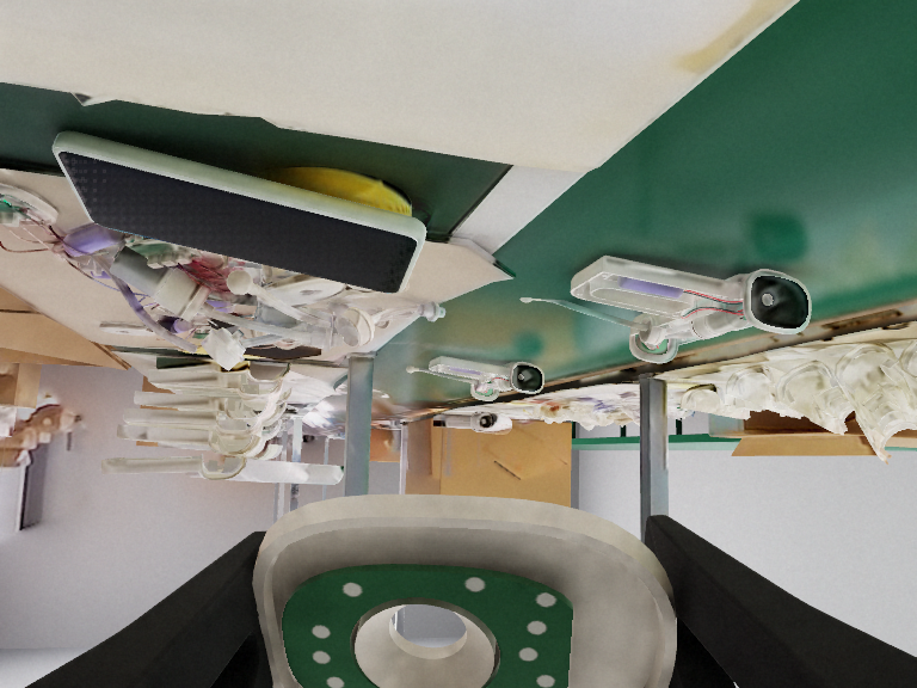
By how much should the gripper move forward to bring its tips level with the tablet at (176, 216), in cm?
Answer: That'd be 26 centimetres.
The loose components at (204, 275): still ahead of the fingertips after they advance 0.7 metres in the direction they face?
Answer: No
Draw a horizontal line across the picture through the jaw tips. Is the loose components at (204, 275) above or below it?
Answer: In the picture, the loose components at (204, 275) is above the jaw tips.
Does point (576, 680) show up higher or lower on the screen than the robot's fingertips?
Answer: Point (576, 680) is lower in the image.
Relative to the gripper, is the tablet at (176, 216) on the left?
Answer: Yes
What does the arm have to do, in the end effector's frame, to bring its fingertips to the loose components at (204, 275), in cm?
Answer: Go 17 centimetres left, 9 centimetres down and 38 centimetres forward.
